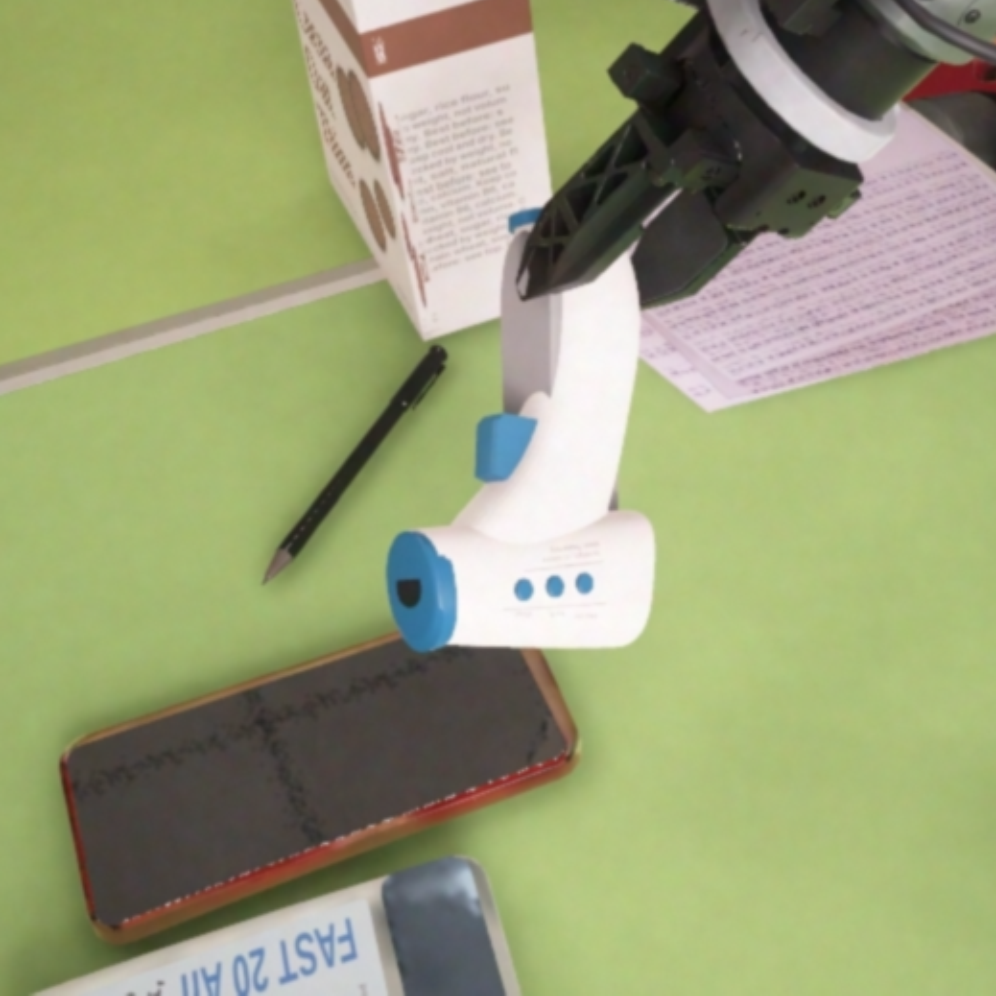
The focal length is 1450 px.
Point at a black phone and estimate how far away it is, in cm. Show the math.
Pixel: (210, 841)
Edges: (75, 851), (550, 670)
Apparent span = sqrt((550 - 75)**2 + (851 - 670)**2) = 508 px
Actual span ~ 16.5 cm
Distance = focal length * actual span / apparent span = 1450 * 16.5 / 508 = 47.1 cm
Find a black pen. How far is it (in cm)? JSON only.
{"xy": [294, 544], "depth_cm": 55.8}
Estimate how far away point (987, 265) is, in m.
0.673
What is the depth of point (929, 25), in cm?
34.9
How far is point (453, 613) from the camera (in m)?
0.411
